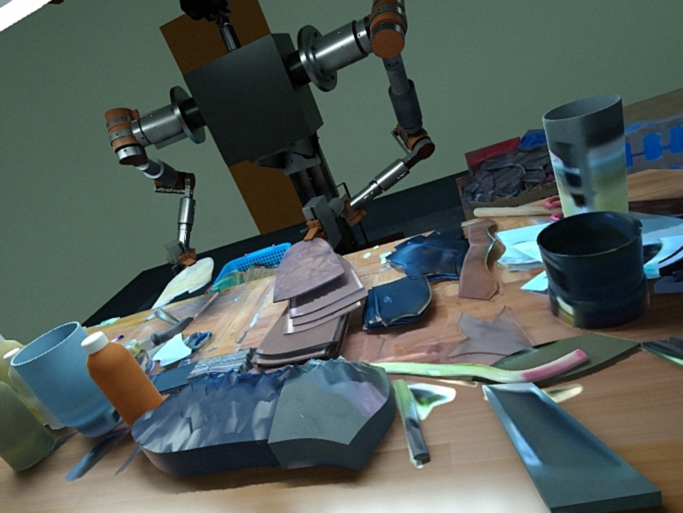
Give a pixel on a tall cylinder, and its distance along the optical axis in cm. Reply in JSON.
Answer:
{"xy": [588, 142], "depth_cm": 71.7}

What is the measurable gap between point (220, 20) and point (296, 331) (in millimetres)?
897

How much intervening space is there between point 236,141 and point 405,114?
498 mm

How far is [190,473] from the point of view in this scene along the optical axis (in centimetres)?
68.2

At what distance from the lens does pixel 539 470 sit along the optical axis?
469 mm

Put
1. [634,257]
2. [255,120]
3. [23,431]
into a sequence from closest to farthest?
1. [634,257]
2. [23,431]
3. [255,120]

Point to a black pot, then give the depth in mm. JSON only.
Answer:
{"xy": [587, 256], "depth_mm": 587}

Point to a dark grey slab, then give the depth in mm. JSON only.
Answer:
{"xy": [567, 485], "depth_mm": 443}

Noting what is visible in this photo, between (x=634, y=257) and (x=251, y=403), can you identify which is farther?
(x=251, y=403)

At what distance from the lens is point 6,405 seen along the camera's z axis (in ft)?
2.771

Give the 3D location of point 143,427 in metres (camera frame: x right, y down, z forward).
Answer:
(-0.345, 0.297, 0.750)

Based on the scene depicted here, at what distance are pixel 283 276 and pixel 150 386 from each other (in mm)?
363

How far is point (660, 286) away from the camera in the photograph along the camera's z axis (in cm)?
65.2

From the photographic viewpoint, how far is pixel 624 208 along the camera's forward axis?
2.544 ft

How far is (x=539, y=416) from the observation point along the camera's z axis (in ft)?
1.731

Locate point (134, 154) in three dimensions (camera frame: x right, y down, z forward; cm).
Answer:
(-62.6, -30.8, 130.3)

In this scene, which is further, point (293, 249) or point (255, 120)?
point (255, 120)

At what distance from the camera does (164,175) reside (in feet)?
4.951

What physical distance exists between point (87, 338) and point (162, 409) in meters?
0.190

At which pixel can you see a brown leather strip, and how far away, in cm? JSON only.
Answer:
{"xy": [478, 276], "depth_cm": 86.4}

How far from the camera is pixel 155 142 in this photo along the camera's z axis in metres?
1.325
